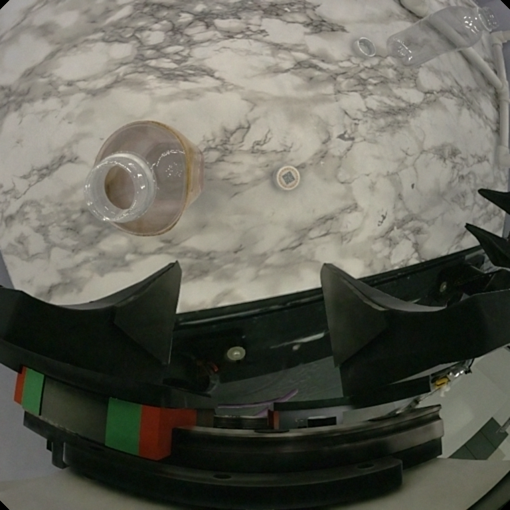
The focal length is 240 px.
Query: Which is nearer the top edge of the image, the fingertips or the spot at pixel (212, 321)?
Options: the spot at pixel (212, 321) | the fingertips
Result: the fingertips
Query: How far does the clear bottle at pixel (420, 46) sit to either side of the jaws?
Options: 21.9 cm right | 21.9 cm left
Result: 21.9 cm right
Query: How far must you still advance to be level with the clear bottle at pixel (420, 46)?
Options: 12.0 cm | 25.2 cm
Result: 25.2 cm
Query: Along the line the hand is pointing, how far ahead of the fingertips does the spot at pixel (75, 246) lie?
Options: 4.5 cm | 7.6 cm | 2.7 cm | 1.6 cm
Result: 7.6 cm
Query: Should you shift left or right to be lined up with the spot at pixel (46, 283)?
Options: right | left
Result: left
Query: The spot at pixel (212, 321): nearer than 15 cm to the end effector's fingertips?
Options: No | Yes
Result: No
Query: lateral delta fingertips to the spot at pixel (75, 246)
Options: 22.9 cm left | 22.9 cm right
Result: 22.9 cm left
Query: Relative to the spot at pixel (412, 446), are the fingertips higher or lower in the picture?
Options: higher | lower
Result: higher
